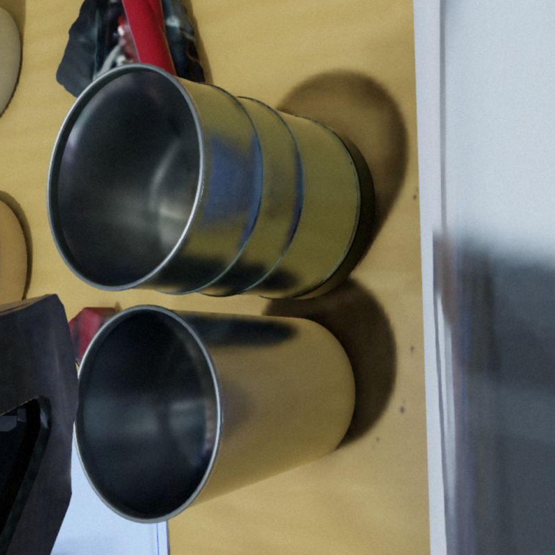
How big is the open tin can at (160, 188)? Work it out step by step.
True span ≈ 12.4 cm
Opposite edges: (51, 152), (362, 255)
Span in pixels = √((362 − 51)² + (255 − 152)²) = 328 px
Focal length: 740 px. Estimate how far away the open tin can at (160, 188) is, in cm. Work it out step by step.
Distance from the camera = focal length × true span ÷ span in pixels = 740 × 12.4 ÷ 328 = 28.0 cm
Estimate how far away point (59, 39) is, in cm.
43.6
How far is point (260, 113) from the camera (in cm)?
26.7
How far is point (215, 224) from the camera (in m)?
0.235
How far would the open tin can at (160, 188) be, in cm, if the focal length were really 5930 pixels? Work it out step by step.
Distance from the camera = focal length × true span ÷ span in pixels = 5930 × 12.4 ÷ 328 = 224.2 cm
